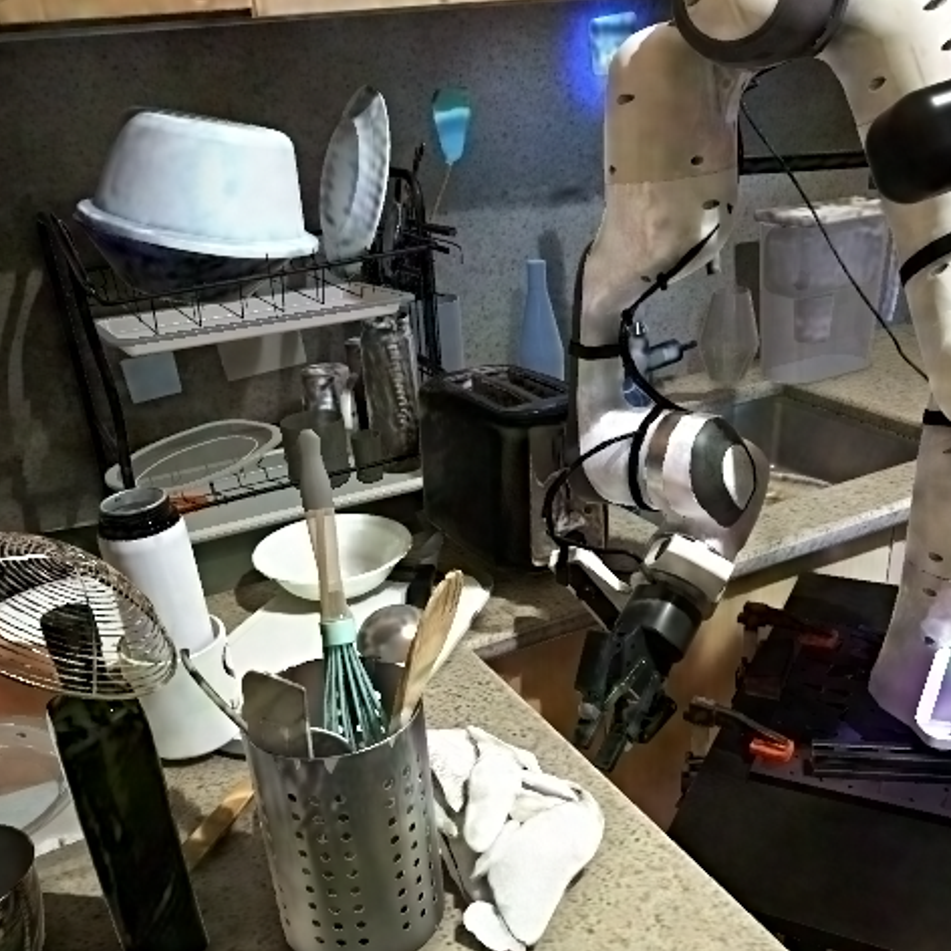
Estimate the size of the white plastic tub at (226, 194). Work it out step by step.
Real span ≈ 21.6 cm
Opposite edges: (105, 164), (302, 204)
Span in pixels = √((302 - 105)² + (204 - 164)²) = 201 px
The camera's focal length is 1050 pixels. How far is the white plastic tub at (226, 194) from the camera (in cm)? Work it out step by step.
Distance = focal length · real span / span in pixels = 1050 · 21.6 / 201 = 112.8 cm
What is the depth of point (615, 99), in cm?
83.9
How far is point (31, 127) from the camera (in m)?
1.244
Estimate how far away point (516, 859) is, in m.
0.729
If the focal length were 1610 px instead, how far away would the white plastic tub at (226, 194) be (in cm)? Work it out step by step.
Distance = focal length · real span / span in pixels = 1610 · 21.6 / 201 = 173.0 cm
